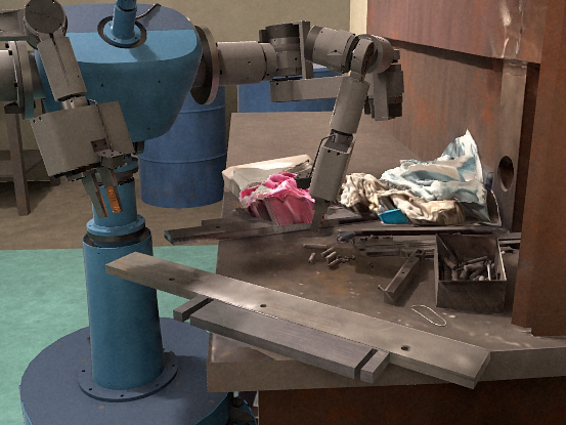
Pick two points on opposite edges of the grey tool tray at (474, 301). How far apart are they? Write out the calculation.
Real size ≈ 9.7 cm
Edge pixels: (435, 270), (505, 275)
Size in pixels = √((505 − 435)² + (275 − 270)²) = 70 px
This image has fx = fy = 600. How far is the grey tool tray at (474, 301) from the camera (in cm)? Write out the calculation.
Distance = focal length × real size / size in pixels = 600 × 9.7 / 70 = 83.1 cm
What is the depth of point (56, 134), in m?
0.817
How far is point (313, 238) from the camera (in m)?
1.114
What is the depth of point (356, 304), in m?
0.862
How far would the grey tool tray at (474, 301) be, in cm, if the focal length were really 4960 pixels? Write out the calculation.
Distance = focal length × real size / size in pixels = 4960 × 9.7 / 70 = 687.3 cm
